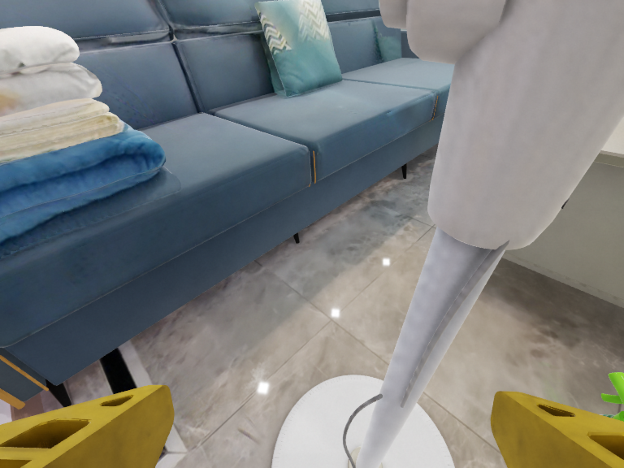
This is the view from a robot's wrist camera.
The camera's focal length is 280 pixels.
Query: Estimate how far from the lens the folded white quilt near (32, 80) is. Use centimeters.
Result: 46.3 centimeters
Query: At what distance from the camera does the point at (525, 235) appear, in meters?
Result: 0.132 meters
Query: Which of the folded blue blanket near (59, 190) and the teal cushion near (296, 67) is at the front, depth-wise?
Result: the folded blue blanket
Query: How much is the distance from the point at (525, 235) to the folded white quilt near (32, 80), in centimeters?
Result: 69.1 centimeters
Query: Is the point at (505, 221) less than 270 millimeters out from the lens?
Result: yes
